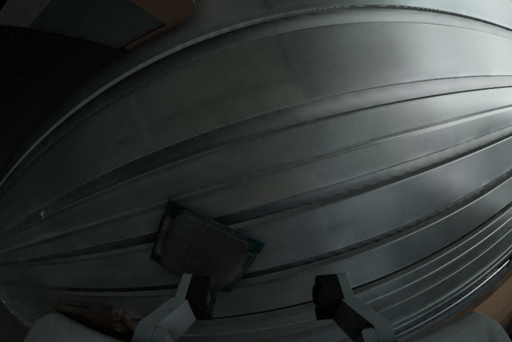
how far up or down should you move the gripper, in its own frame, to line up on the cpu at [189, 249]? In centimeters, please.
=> 1.3 cm up
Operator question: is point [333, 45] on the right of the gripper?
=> Yes
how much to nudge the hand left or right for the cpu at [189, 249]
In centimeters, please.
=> 3.9 cm to the left
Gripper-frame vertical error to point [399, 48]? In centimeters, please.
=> 11.4 cm up
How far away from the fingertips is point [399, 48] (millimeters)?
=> 132 mm
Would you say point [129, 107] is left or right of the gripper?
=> Left
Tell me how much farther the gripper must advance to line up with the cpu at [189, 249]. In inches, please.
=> 0.3 in
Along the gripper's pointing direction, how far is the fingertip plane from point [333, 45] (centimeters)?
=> 2.2 cm
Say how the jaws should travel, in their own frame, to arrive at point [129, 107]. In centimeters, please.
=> 6.1 cm to the left, 8.4 cm up, 1.8 cm forward
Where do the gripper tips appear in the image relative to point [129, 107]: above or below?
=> Below
